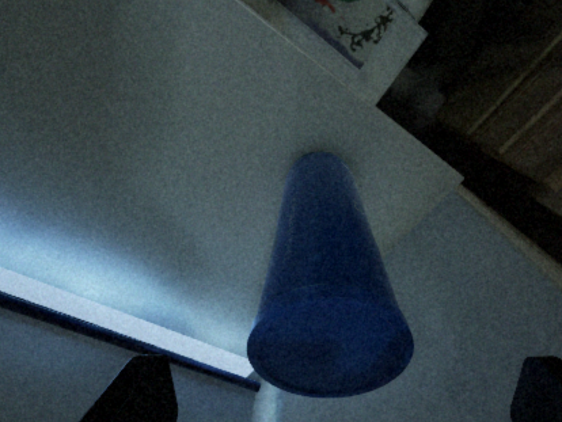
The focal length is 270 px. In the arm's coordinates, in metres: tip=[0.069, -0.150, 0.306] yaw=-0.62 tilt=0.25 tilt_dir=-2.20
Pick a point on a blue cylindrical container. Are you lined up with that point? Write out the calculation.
Blue cylindrical container: at (335, 221)
Spot straight below the gripper: (320, 142)
Error right in the picture ≈ 0.006 m
Error up in the picture ≈ -0.008 m
Picture right, in the arm's axes = (cos(yaw), sin(yaw)) = (cos(-0.62), sin(-0.62)) = (0.814, -0.581)
Picture up, in the arm's axes = (-sin(yaw), cos(yaw)) = (0.581, 0.814)
Move = error right · picture right + error up · picture up = 0.006 · (0.814, -0.581) + (-0.008) · (0.581, 0.814) = (0.000, -0.010) m
Goal = tip + move = (0.069, -0.150) + (0.000, -0.010) = (0.069, -0.160) m
Distance to move = √(0.000² + (-0.010)²) = 0.010 m
Lined up (within 0.02 m)? 0.010 < 0.02, so yes
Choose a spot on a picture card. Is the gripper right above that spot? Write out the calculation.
Picture card: at (359, 27)
Spot straight below the gripper: (320, 142)
Error right in the picture ≈ 0.055 m
Error up in the picture ≈ 0.108 m
Picture right, in the arm's axes = (cos(yaw), sin(yaw)) = (cos(-0.62), sin(-0.62)) = (0.814, -0.581)
Picture up, in the arm's axes = (-sin(yaw), cos(yaw)) = (0.581, 0.814)
Move = error right · picture right + error up · picture up = 0.055 · (0.814, -0.581) + 0.108 · (0.581, 0.814) = (0.108, 0.056) m
Goal = tip + move = (0.069, -0.150) + (0.108, 0.056) = (0.177, -0.094) m
Distance to move = √(0.108² + 0.056²) = 0.122 m
Lined up (within 0.02 m)? 0.122 ≥ 0.02, so no
